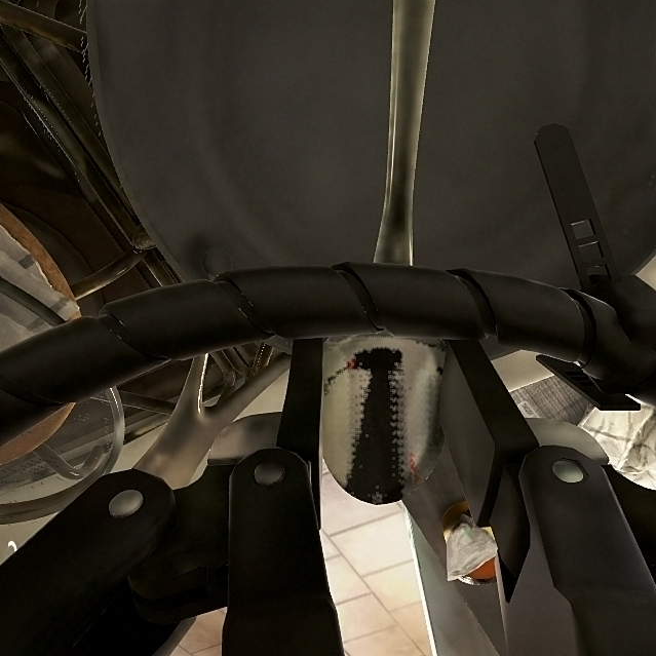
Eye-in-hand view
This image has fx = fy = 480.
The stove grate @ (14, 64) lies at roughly 7.8 in from the camera.
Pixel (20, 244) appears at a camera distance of 7.4 in.
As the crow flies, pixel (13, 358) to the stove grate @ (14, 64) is 7.7 in.
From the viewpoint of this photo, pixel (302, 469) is 2.7 in away.
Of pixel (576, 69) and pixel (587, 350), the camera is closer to pixel (587, 350).
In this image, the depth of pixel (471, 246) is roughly 8.4 in.
